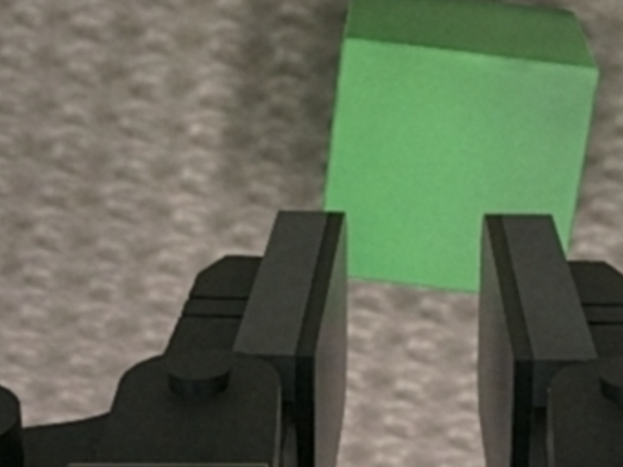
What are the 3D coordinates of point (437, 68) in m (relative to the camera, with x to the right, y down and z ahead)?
(0.017, -0.023, 0.215)

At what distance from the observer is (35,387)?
278 millimetres

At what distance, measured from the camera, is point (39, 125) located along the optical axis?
26.0 centimetres

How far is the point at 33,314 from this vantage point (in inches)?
10.74

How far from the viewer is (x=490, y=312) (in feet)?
0.48

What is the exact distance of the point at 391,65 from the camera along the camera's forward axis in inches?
8.47

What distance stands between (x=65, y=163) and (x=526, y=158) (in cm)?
8.4

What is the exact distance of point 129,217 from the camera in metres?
0.27

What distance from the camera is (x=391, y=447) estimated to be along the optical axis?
0.28 meters

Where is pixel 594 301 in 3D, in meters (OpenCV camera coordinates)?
(0.026, 0.006, 0.142)

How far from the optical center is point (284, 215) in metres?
0.15

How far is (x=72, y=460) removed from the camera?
11.5cm

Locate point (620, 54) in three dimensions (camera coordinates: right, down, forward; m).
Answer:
(0.050, -0.029, 0.249)
